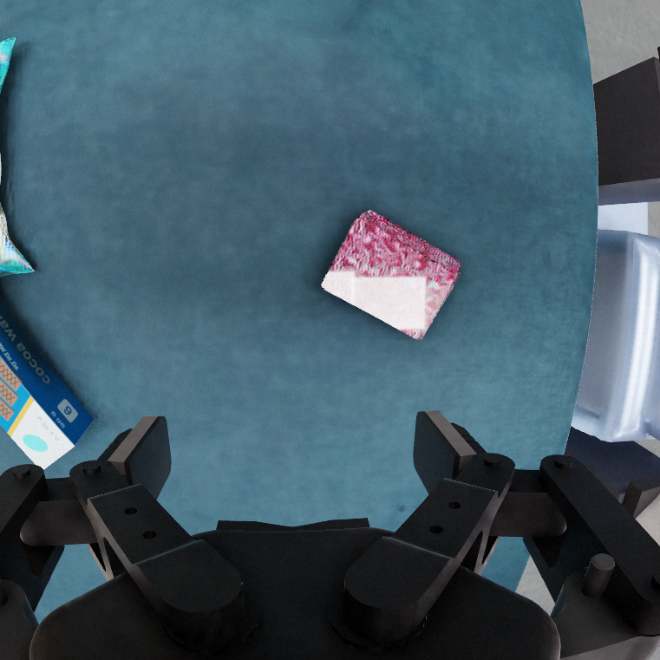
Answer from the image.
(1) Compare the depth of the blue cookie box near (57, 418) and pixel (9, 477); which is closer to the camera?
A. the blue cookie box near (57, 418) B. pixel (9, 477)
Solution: B.
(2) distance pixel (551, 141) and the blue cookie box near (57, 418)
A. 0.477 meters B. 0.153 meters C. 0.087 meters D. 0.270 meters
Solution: A.
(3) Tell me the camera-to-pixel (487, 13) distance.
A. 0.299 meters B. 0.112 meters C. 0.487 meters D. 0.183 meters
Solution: A.
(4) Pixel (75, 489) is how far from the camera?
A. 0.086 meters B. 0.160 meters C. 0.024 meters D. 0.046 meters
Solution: A.
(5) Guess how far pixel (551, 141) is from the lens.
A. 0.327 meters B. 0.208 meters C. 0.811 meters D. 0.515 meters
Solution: A.
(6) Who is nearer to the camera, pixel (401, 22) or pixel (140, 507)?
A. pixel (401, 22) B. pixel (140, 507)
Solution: B.
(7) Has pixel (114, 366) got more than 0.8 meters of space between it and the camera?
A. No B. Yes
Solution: A.
